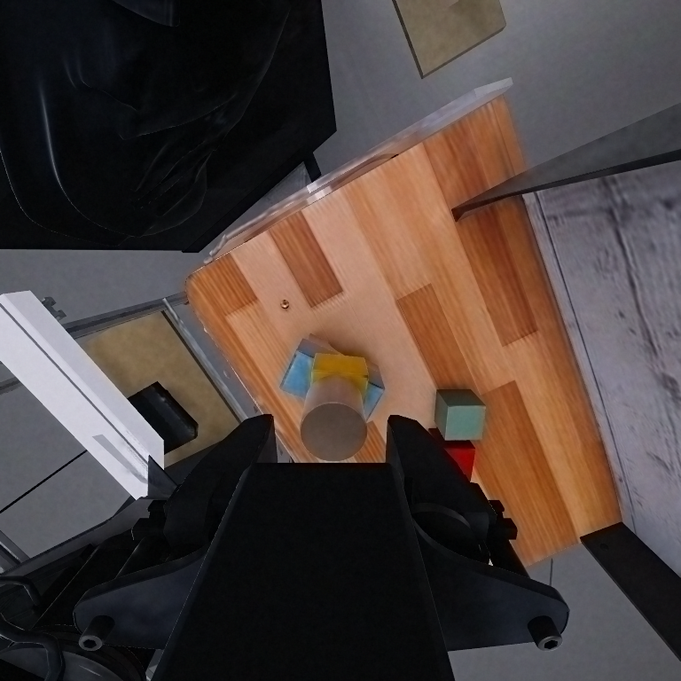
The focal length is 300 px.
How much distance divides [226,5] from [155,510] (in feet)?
1.03

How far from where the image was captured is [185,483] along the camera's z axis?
0.08 meters

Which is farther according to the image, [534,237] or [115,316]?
[115,316]

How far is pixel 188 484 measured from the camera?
0.262 ft

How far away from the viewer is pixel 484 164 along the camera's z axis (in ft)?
0.68

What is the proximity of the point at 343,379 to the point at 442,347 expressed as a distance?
12.2 centimetres

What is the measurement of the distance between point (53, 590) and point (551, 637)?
356 mm

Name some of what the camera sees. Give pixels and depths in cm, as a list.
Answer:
- natural wood cylinder (342,412): 12.7 cm
- yellow cube (321,362): 16.6 cm
- green cube (457,411): 22.6 cm

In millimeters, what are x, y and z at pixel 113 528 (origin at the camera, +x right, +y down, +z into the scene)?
(-201, 165, 268)

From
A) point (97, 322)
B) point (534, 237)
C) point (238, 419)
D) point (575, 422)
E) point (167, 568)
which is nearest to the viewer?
point (167, 568)

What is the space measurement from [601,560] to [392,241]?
33.9cm

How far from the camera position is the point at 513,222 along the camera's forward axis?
21.6 centimetres

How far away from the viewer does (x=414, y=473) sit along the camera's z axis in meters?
0.09

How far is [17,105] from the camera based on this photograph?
0.21 m

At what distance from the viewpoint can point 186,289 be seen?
0.23m

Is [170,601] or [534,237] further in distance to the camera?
[534,237]

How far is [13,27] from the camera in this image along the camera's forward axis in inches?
7.89

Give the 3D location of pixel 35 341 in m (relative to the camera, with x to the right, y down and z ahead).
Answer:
(-0.225, 0.001, 0.224)
